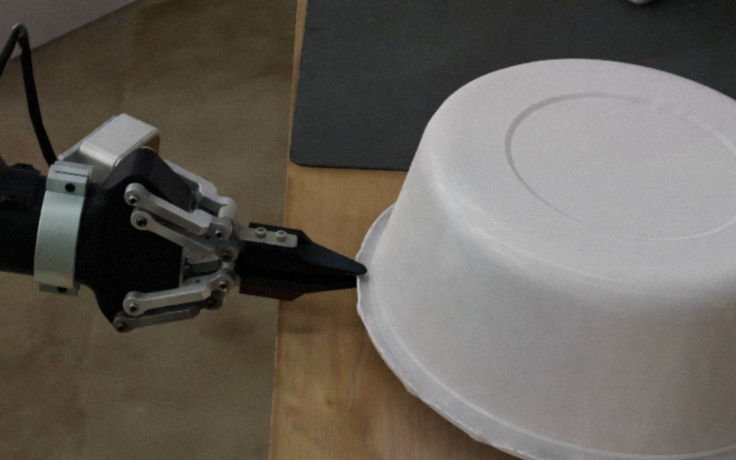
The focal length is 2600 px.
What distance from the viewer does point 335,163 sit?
1.390 metres

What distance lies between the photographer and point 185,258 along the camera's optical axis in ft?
4.188

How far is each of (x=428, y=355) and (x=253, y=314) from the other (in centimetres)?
130.3

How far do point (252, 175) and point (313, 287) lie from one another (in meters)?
1.428

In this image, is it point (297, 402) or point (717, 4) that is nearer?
point (297, 402)

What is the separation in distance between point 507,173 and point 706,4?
0.387 meters

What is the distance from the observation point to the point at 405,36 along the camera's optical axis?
1.497 meters

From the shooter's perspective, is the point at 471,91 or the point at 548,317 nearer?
the point at 548,317

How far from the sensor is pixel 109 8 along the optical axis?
2918 mm

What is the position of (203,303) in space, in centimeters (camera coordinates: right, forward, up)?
(-8.0, 126.2, -3.6)

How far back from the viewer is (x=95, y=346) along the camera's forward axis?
8.015 feet

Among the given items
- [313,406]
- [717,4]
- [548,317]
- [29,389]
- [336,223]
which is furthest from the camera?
[29,389]

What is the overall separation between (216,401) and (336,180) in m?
1.025

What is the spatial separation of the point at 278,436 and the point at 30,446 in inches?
45.17

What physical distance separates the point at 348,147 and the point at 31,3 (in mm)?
1479

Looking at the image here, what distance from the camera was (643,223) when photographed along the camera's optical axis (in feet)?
3.851

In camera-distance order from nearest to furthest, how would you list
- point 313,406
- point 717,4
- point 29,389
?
point 313,406 → point 717,4 → point 29,389

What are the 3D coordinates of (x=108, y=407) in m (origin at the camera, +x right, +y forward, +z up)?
(-0.237, 2.371, -0.162)

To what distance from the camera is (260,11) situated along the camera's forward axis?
2943mm

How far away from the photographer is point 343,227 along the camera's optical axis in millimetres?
1347

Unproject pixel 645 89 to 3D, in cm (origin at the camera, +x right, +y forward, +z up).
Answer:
(13.5, 126.4, 6.9)

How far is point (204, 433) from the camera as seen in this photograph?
2.345 metres

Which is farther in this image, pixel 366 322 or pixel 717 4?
pixel 717 4
